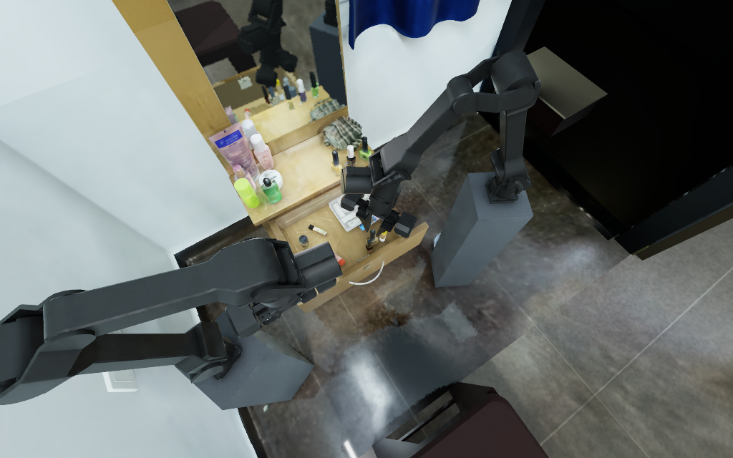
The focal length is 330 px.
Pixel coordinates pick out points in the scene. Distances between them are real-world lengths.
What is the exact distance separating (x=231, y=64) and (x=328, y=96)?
0.874 feet

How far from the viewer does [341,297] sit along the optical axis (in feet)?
4.515

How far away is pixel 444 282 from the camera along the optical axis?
1.330 m

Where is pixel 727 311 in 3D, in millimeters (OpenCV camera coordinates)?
(1477, 338, 1344)

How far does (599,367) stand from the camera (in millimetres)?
1253

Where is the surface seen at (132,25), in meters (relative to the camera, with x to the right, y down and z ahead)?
(-0.373, -0.324, 0.523)

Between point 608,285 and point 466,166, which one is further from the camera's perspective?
point 466,166

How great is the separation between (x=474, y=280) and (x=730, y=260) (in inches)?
44.70

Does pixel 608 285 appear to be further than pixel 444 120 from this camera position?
Yes

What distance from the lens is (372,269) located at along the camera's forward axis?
0.897 meters

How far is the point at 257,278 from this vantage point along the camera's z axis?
1.257 ft

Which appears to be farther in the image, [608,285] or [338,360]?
[608,285]

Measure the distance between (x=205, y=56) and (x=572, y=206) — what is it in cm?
160.8

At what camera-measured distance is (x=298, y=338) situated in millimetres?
1305

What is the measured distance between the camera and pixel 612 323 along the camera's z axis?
4.345 ft

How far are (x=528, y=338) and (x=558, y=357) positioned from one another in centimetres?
12.3

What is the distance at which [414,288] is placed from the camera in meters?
1.391
